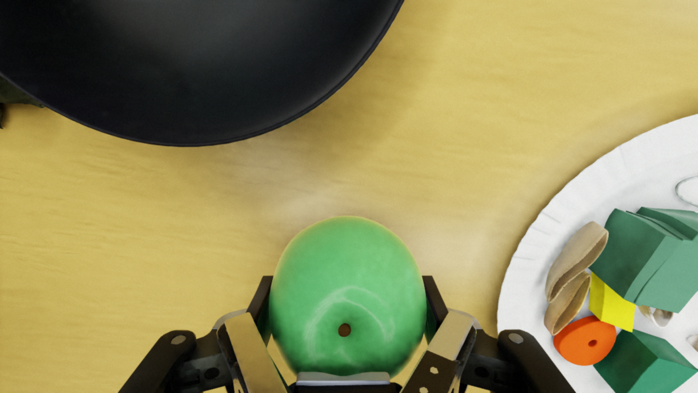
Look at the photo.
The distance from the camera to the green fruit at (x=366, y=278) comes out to 13 centimeters.
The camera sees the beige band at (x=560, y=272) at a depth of 19 centimeters.
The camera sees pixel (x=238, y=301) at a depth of 23 centimeters.
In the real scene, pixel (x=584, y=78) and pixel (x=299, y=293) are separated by 18 centimeters, point to point.
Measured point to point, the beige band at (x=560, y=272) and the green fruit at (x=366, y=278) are 13 centimeters apart.
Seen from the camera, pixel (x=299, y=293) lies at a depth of 14 centimeters.
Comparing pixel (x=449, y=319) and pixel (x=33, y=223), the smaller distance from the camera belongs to pixel (x=449, y=319).
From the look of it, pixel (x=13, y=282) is 22 centimeters from the camera.
